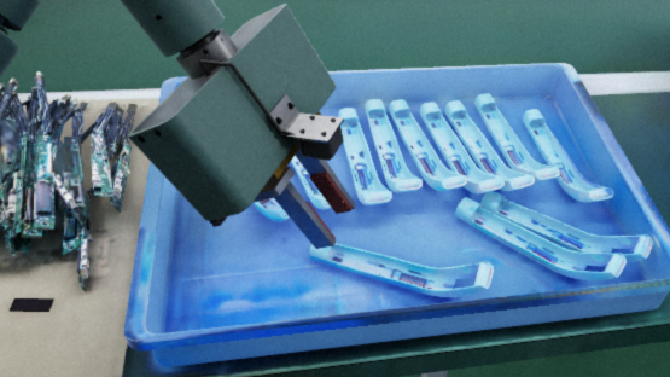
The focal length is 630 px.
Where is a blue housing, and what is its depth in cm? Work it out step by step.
Pixel: (373, 265)
Opposite edges: (317, 261), (491, 282)
Size in pixels = √((491 - 317)² + (282 - 261)²) = 175 px
Actual size ≈ 15.6 cm
Distance from the camera = focal length × actual size / size in pixels = 630 × 15.6 / 175 = 56.2 cm
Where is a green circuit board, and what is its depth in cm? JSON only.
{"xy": [104, 180], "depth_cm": 56.4}
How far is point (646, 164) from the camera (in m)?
0.70
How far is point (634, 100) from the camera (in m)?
0.79
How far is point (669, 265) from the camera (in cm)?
55.1
